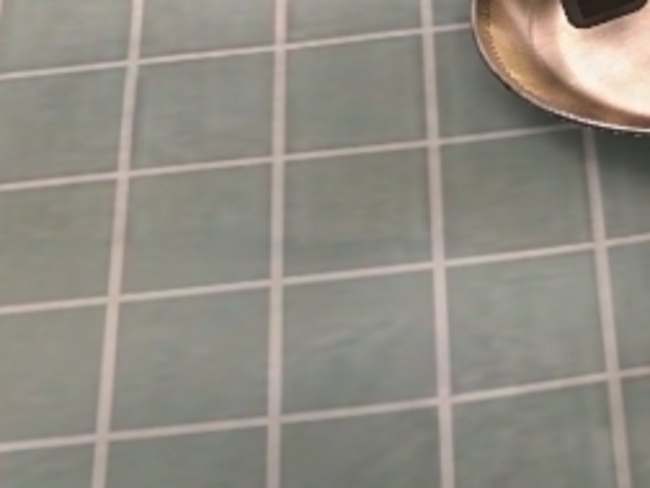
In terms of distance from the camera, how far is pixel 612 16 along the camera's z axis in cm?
80.8

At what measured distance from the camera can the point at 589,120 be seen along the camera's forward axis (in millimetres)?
762

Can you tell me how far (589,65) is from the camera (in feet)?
2.625

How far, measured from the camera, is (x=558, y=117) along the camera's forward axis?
0.768 meters
